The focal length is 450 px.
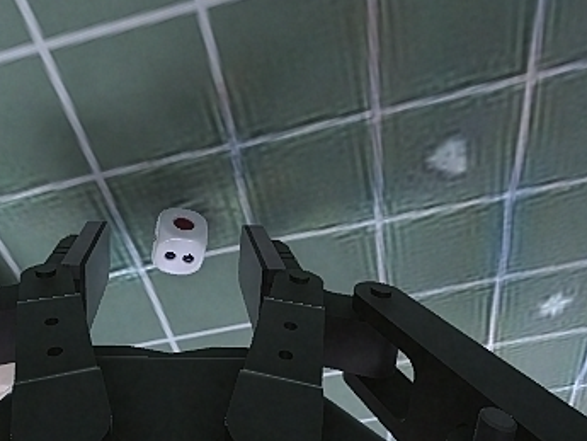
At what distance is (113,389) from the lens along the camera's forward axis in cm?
7.2

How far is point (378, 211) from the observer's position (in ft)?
0.602

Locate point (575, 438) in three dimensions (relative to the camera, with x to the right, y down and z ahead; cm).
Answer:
(3.9, 3.1, 8.1)

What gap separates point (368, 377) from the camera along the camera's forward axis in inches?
4.65

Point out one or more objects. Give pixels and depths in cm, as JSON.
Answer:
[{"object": "small white die", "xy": [182, 227], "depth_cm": 15.8}]

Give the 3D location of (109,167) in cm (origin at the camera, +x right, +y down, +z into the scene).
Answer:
(-6.4, -1.8, 14.6)

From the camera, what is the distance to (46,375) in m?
0.064

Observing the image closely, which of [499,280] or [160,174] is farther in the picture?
[499,280]

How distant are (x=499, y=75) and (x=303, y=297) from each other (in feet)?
0.333

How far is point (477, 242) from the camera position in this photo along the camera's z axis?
8.05 inches

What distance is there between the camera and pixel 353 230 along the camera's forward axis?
18.7 centimetres

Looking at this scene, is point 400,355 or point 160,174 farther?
point 400,355

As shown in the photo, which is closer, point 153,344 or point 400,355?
point 153,344

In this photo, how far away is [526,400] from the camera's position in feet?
0.286

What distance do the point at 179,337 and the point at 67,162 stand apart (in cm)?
10.2

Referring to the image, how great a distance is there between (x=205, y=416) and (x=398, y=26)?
0.392 ft

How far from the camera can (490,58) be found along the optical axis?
15.3cm

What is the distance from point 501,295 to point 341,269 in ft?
0.251
